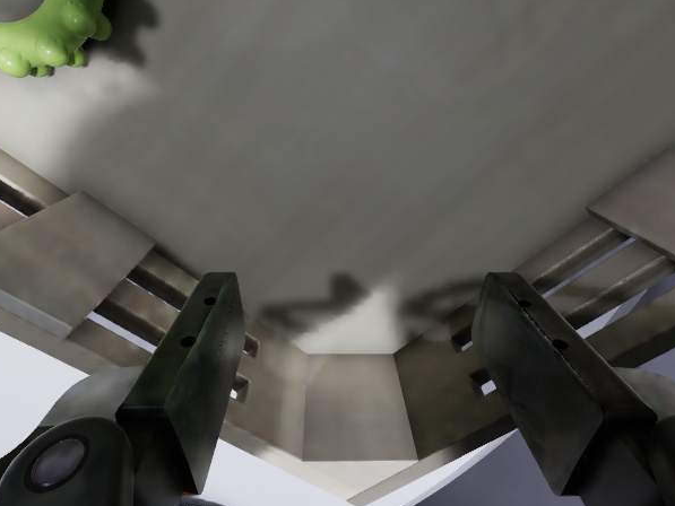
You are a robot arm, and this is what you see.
20cm — is the lime green ring at (13, 49) closer than that to the camera? Answer in JSON.
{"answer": true}
Measure the straight-line distance from the lime green ring at (13, 49) to pixel (552, 500). In centimetres, please. Answer in JSON.
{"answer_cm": 148.0}
Can you tell how far pixel (552, 500) is from the camera? In centimetres, please. Answer in JSON.
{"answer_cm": 105.6}
Out of pixel (635, 287) and pixel (369, 403), which one is the farther away? Answer in JSON.
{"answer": "pixel (369, 403)"}
Let me know whether pixel (596, 325) is farther from the camera than 30cm. Answer in JSON.
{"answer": false}
what is distance between pixel (596, 325) and pixel (635, 287)
In centimetres, please. Answer in JSON.
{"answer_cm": 6.6}
Tell me how far into the scene pixel (319, 83) sits, measured from the camera. In centimetres, please. Answer in JSON.
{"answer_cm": 10.2}
